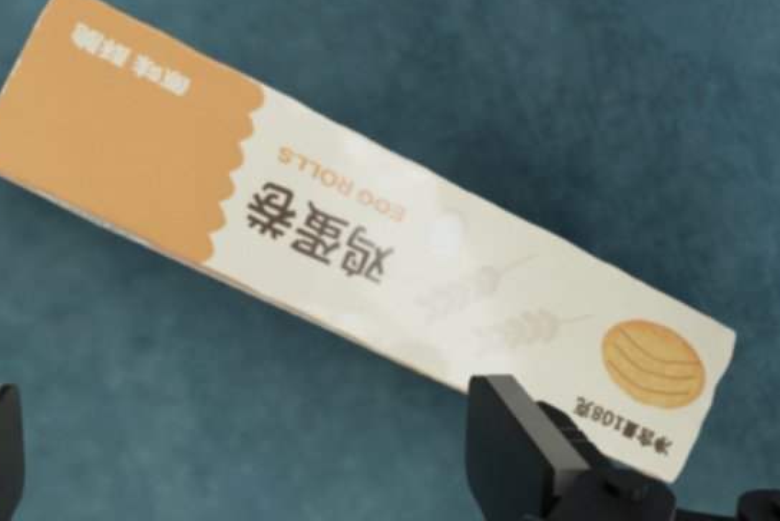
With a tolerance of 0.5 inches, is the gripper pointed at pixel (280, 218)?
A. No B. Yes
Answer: A. No
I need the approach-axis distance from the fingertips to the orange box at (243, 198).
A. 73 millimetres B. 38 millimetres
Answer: A. 73 millimetres
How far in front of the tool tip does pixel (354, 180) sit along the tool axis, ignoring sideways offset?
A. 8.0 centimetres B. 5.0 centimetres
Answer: A. 8.0 centimetres
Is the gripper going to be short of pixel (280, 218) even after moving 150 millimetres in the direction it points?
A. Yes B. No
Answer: B. No
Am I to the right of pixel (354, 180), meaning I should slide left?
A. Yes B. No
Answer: B. No
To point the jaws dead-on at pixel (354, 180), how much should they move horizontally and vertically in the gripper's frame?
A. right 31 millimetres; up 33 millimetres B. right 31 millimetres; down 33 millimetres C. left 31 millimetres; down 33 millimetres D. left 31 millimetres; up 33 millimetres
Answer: A. right 31 millimetres; up 33 millimetres
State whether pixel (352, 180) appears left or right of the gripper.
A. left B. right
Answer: B. right
